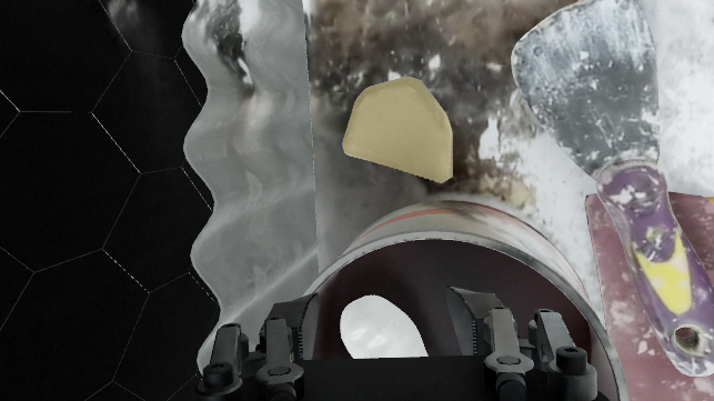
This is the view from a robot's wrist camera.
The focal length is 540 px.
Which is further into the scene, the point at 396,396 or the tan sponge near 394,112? the tan sponge near 394,112
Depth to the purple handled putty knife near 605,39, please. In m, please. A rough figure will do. about 0.28 m
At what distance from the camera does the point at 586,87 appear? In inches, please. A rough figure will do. about 11 in
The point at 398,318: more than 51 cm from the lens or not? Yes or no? no
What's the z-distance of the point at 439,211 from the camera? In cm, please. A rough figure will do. about 30 cm
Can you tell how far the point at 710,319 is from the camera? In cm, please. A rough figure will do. about 28 cm
